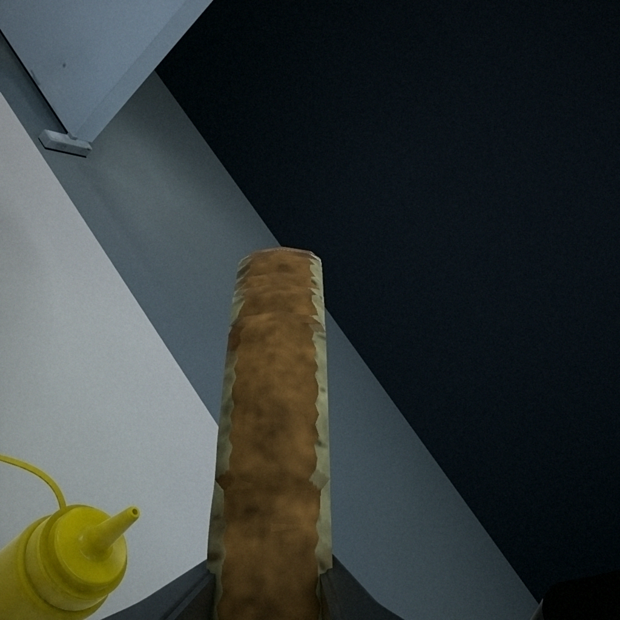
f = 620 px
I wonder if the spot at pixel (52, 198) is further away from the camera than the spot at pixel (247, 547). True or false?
true
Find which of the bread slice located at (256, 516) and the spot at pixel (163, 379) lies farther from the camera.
the spot at pixel (163, 379)
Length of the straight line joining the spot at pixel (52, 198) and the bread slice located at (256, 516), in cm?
65.2 cm
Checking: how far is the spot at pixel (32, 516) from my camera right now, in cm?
42.3 cm
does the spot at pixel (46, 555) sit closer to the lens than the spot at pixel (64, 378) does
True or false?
true
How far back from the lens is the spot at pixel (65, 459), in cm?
47.3 cm
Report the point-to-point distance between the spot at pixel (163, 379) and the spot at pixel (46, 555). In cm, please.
37.5 cm
